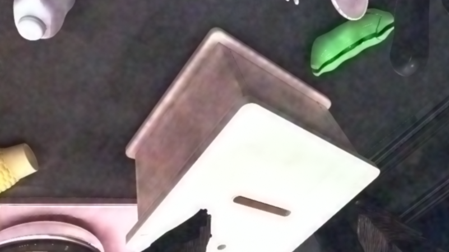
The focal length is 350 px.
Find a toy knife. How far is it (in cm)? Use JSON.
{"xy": [407, 11], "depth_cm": 17.3}
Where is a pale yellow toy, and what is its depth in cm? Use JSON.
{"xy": [19, 162], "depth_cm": 28.1}
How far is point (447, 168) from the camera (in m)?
0.548
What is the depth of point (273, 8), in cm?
29.1
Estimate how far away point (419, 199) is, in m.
0.576
